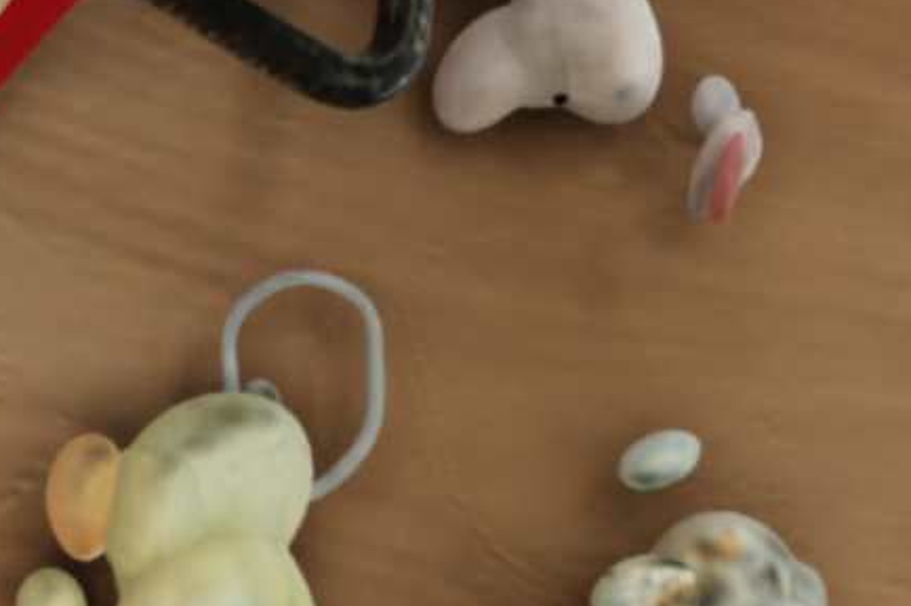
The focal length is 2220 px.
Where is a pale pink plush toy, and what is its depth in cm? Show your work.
Position in the image: (567, 24)
Edges: (461, 32), (656, 21)
Size in the image = sqrt((656 - 461)**2 + (32 - 21)**2) = 195 px
True size ~ 3.5 cm
Depth = focal length * true size / size in the image = 2220 * 3.5 / 195 = 39.8 cm
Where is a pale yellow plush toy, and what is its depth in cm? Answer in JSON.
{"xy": [188, 575], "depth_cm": 32.2}
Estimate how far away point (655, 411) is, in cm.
39.8
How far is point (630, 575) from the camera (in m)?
0.36
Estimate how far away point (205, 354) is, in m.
0.36
